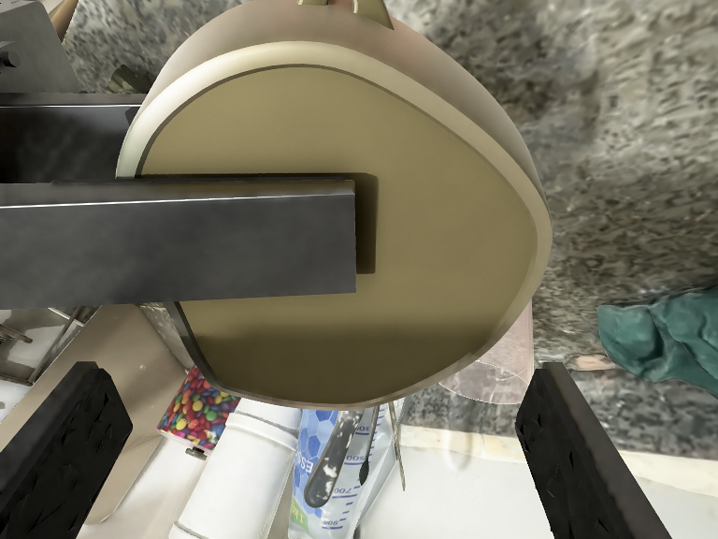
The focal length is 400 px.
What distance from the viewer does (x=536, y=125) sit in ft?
0.711

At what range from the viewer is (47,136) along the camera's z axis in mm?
97

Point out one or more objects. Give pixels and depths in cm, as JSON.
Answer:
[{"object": "white container", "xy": [243, 476], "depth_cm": 49.5}, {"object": "black handled plaster knife", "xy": [332, 464], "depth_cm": 39.9}]

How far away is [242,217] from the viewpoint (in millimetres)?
66

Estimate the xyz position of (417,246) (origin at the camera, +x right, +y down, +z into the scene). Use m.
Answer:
(0.012, -0.005, 0.081)

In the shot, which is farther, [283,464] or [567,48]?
[283,464]

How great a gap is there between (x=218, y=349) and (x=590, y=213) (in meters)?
0.240

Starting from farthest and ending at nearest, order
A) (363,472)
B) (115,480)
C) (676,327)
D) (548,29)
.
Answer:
(115,480) → (363,472) → (676,327) → (548,29)

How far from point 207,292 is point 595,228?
259 mm

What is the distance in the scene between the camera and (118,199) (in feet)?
0.206

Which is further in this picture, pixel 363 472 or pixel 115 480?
pixel 115 480

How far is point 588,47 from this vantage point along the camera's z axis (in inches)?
7.08

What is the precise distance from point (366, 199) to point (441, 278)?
2.6cm

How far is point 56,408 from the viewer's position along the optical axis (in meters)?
0.079

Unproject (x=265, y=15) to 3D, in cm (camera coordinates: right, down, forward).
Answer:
(-1.5, -3.9, 6.2)

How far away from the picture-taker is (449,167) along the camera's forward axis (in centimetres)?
6.9

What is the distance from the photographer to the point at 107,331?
67.7 cm
